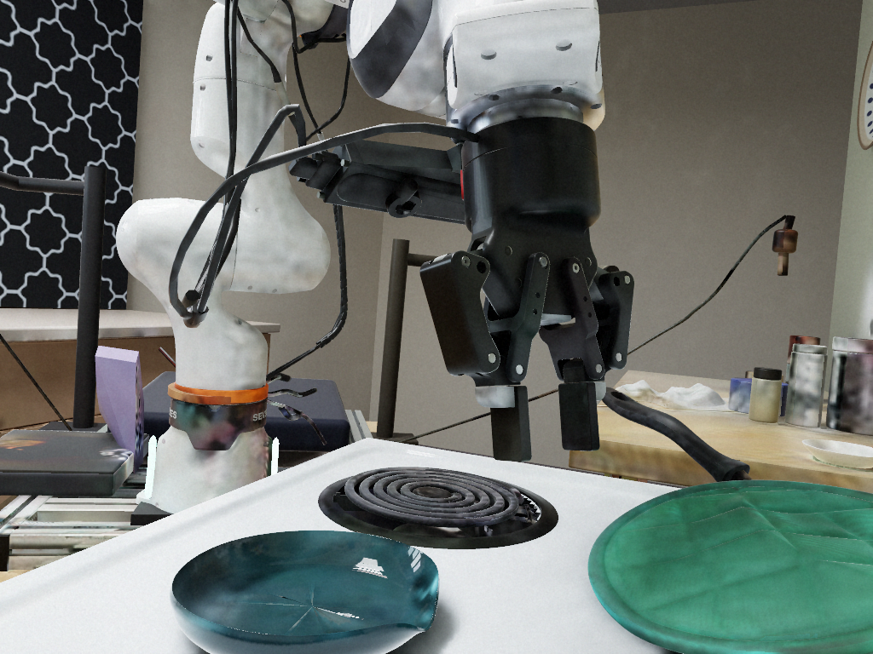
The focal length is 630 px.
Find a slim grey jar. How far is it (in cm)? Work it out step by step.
Location: (808, 375)
Edges: (802, 426), (810, 344)
Size in the image = √((810 − 802)² + (426 − 344)²) = 82 px
True size ≈ 13.8 cm
Depth = focal length × true size / size in the image = 630 × 13.8 / 82 = 106.0 cm
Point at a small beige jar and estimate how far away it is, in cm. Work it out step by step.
Location: (759, 412)
Edges: (763, 422), (768, 367)
Size in the image = √((768 − 763)² + (422 − 367)²) = 55 px
True size ≈ 9.3 cm
Depth = focal length × true size / size in the image = 630 × 9.3 / 55 = 106.5 cm
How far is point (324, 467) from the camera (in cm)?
58.3
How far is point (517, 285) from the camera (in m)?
0.319
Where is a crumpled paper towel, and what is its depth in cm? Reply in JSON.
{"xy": [670, 398], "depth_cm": 121.4}
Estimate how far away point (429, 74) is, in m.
0.402
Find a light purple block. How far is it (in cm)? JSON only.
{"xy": [128, 434], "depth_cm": 93.2}
